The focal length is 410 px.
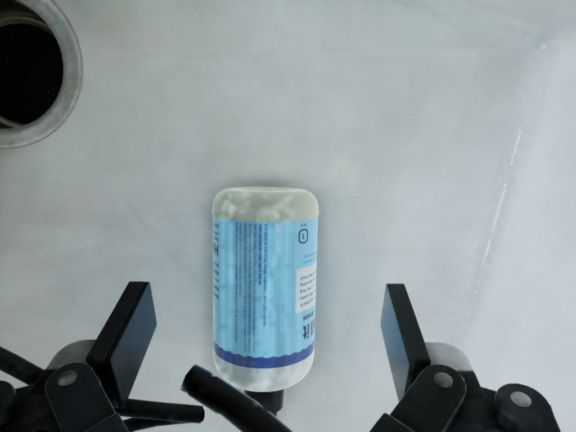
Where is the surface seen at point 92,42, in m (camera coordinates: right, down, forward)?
(-0.131, -0.117, 0.279)

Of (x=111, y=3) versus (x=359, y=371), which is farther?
(x=359, y=371)

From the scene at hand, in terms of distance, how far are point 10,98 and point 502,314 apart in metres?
0.39

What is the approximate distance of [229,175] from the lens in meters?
0.29

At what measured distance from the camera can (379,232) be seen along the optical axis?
0.988 ft

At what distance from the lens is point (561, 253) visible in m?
0.24

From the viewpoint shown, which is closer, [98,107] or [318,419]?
[98,107]

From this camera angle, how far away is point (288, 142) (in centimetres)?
28.9

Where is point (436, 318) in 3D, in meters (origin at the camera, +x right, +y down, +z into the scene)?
(0.112, 0.077, 0.312)

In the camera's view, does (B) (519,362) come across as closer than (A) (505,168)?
Yes

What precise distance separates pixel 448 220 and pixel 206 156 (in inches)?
7.08

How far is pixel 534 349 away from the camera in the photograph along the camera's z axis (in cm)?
24.5

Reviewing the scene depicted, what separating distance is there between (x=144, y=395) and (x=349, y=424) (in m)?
0.16

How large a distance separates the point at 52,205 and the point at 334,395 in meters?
0.25

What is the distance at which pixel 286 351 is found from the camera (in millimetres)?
245

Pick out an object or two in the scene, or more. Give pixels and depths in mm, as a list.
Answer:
- bottle (249, 332): 241 mm

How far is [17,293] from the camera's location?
29.5cm

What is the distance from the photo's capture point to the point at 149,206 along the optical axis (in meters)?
0.29
